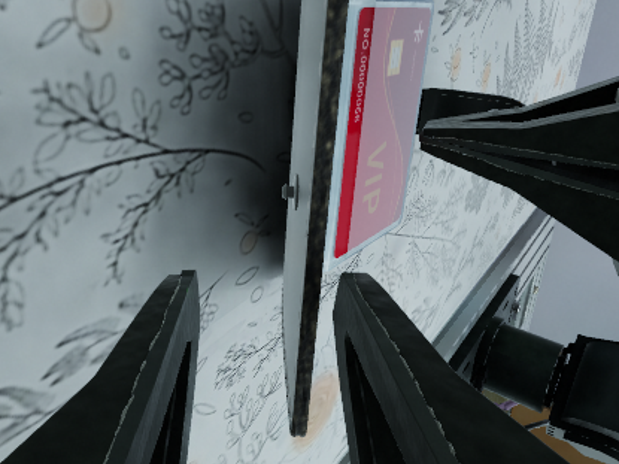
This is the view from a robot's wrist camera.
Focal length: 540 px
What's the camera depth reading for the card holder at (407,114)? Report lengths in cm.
21.0
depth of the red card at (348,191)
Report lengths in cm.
18.9
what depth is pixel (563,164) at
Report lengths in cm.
18.4
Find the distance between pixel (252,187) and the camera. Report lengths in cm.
16.8
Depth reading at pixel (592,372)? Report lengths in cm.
45.3
